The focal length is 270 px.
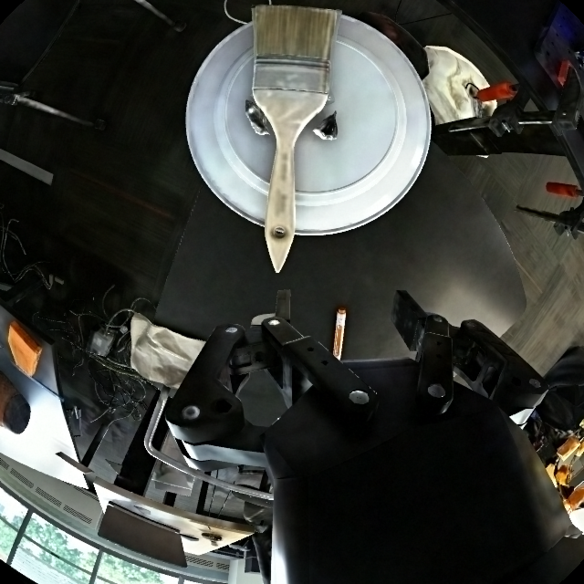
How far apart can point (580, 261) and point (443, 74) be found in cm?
144.3

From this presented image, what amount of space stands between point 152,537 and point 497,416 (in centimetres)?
107.0

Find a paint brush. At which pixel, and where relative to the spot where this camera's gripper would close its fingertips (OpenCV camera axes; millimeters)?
(299,57), offset (-26, -158, -40)

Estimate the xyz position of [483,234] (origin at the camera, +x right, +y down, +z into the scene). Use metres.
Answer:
(0.246, -0.074, 0.286)

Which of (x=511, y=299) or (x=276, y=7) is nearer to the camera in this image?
(x=276, y=7)

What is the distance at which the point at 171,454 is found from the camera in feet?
3.574

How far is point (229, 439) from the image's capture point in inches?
2.85

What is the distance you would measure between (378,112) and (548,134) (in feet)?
1.209

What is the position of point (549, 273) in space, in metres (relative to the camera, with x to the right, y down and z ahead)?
(1.450, -0.105, 1.046)

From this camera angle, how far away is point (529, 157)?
0.805m

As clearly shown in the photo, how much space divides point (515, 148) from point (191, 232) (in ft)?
1.922

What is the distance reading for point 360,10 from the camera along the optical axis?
1.976ft

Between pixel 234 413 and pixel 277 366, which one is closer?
pixel 234 413

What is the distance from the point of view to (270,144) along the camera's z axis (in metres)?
0.170

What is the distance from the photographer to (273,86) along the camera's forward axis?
0.463 ft

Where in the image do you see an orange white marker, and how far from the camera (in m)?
(339, 323), 0.327 m

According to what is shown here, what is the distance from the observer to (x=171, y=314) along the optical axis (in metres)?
0.334

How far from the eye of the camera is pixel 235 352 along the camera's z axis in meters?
0.112

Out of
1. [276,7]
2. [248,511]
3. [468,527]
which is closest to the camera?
[468,527]
